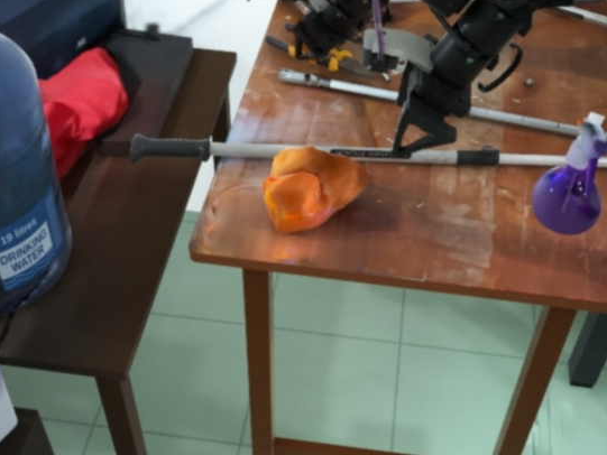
3D distance between the purple spray bottle at <555, 212> and the orange cloth at <301, 173>	0.33 m.
the orange cloth at <301, 173> vs the point at <152, 113> nearer	The orange cloth at <301, 173>.
the point at <49, 58> ↔ the point at <109, 26> distance	0.18 m.
farther from lens, the point at <2, 294> or the purple spray bottle at <555, 212>	The point at <2, 294>.
